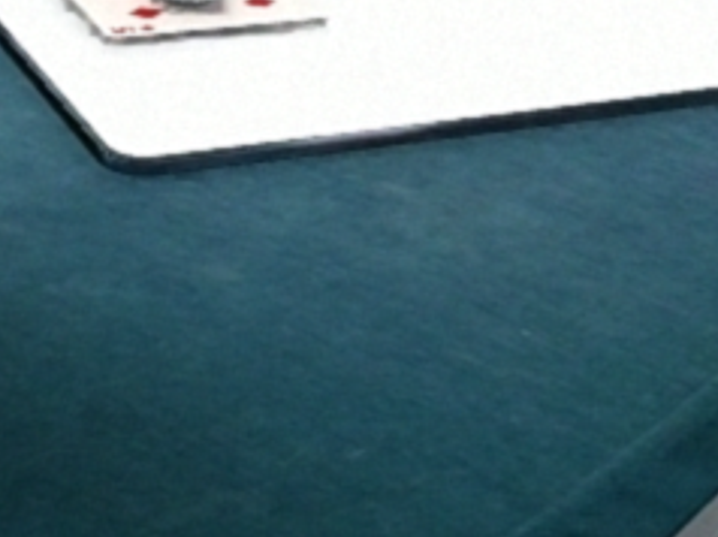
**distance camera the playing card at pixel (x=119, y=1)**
about 624 mm

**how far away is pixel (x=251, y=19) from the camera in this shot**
about 625 mm

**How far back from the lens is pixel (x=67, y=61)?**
about 584 mm

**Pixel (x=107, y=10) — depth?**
about 615 mm

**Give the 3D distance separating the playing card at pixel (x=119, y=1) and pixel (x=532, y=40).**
about 149 mm

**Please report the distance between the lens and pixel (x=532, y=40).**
about 646 mm

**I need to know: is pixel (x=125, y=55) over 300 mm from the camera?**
yes

